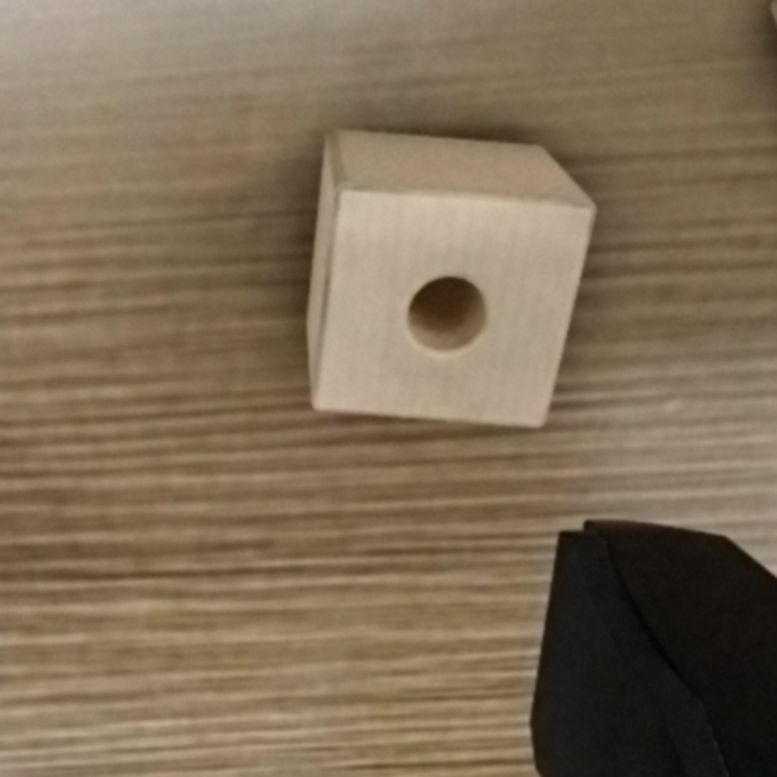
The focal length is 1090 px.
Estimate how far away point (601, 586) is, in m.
0.074
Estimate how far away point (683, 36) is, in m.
0.144
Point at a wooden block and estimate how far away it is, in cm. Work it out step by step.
Location: (447, 283)
Endpoints: (438, 419), (461, 139)
Span in pixels = sqrt((461 - 438)**2 + (419 - 139)**2) = 281 px
Real span ~ 3.9 cm
Distance = focal length * real span / span in pixels = 1090 * 3.9 / 281 = 15.1 cm
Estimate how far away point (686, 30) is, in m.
0.143
